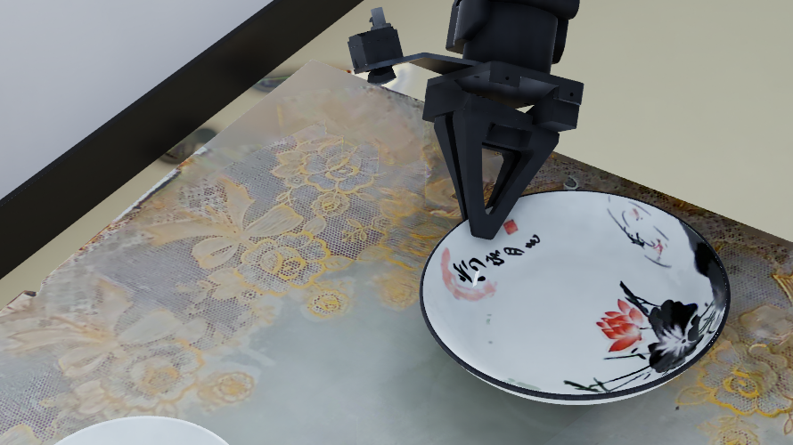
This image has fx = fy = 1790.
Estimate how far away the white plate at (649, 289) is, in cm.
105.0
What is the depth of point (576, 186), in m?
1.22
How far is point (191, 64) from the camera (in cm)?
249.7
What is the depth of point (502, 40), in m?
1.12
